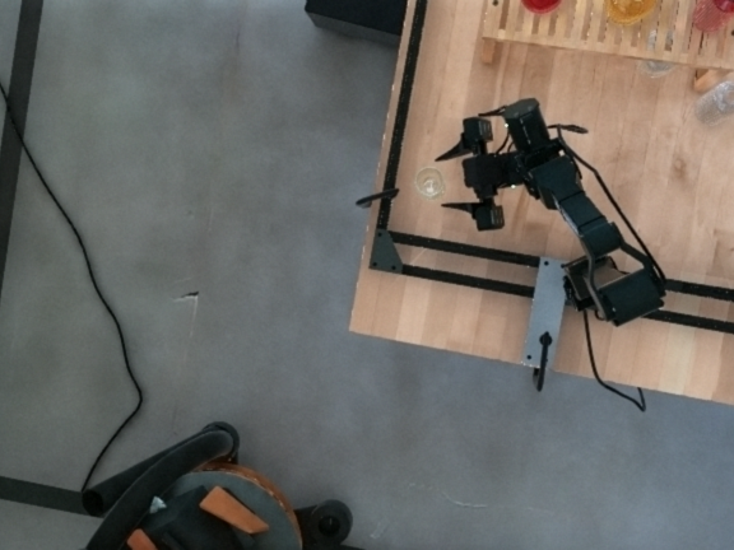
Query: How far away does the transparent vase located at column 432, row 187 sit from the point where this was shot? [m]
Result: 1.52 meters
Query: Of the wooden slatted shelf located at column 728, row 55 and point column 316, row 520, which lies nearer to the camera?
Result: the wooden slatted shelf located at column 728, row 55
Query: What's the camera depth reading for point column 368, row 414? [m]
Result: 2.30 meters
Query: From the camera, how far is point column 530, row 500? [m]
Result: 2.26 meters
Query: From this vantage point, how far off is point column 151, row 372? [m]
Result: 2.37 meters
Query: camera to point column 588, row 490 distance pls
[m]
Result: 2.24 meters
